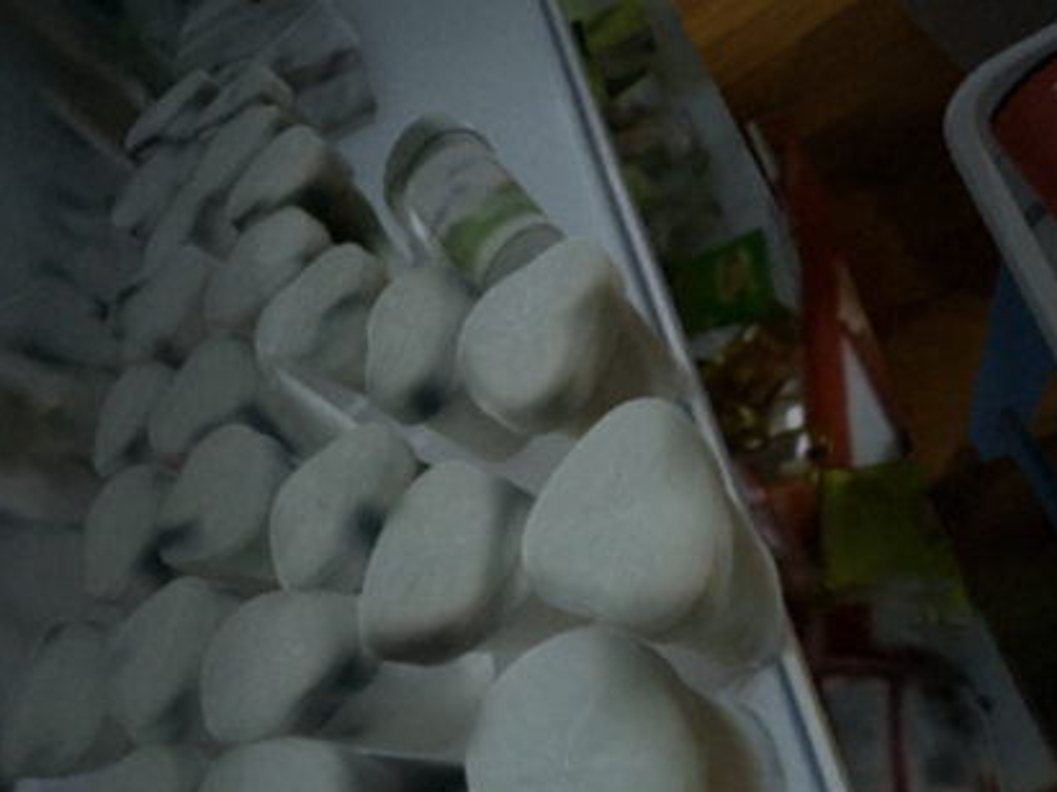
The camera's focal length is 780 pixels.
[INFO] breadth of the lidded jar located at x=646, y=482: 5 cm
[INFO] 3D dist the lidded jar located at x=646, y=482 to the long red white package located at x=880, y=430: 62 cm
